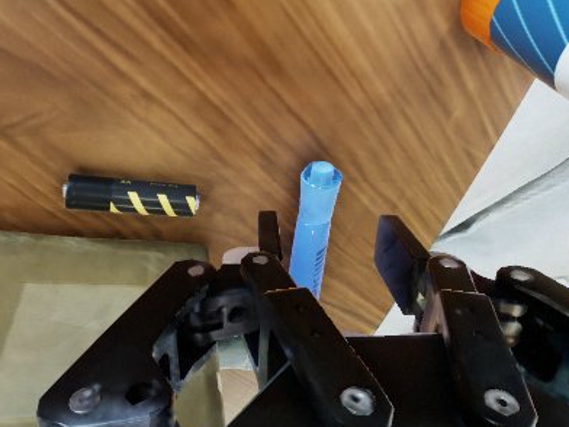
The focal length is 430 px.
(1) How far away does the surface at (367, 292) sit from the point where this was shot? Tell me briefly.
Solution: The estimated depth of the surface at (367, 292) from the camera is 259 millimetres.
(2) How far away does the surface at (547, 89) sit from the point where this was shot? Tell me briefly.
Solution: The estimated depth of the surface at (547, 89) from the camera is 546 millimetres.
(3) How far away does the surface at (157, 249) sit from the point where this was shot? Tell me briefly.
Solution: The estimated depth of the surface at (157, 249) from the camera is 187 millimetres.
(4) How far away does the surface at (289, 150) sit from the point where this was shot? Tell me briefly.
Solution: The estimated depth of the surface at (289, 150) from the camera is 176 millimetres.
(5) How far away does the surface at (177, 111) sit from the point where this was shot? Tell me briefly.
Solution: The estimated depth of the surface at (177, 111) from the camera is 153 millimetres.
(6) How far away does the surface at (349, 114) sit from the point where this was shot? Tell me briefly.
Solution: The estimated depth of the surface at (349, 114) from the camera is 170 millimetres.
